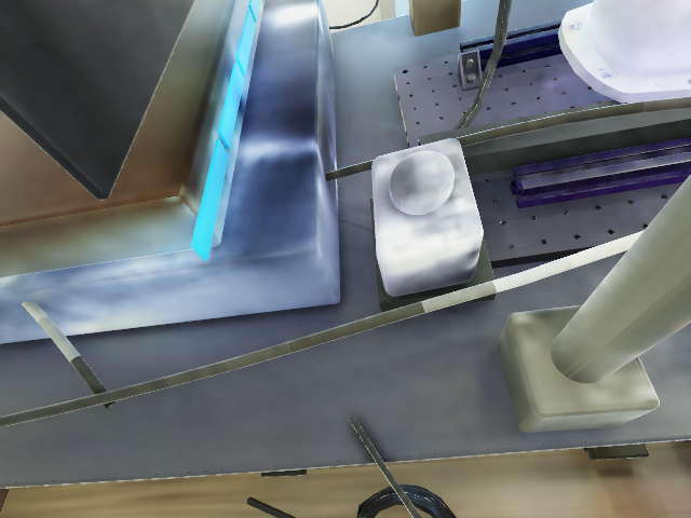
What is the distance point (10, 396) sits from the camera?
0.354 meters

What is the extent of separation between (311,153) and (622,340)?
242mm

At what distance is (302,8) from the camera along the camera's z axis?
0.457 meters

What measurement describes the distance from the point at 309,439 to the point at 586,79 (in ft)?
1.238

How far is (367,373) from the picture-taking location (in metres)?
0.295

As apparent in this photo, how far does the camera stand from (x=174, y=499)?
103.3 centimetres

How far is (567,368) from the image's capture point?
8.19 inches

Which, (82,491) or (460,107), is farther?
(82,491)

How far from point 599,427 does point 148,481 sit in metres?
1.217

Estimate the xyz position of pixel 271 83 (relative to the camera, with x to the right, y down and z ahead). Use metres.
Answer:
(-0.074, -0.177, 0.380)

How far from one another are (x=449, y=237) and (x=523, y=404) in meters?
0.113

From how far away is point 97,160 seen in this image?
0.194 m

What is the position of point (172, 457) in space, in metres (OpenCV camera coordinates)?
(-0.134, 0.154, 0.293)

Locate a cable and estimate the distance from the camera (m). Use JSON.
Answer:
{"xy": [323, 337], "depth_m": 0.246}

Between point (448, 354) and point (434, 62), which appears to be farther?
point (434, 62)

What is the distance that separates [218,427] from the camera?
297 mm

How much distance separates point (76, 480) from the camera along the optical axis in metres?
0.299

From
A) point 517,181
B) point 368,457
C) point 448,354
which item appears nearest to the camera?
point 368,457
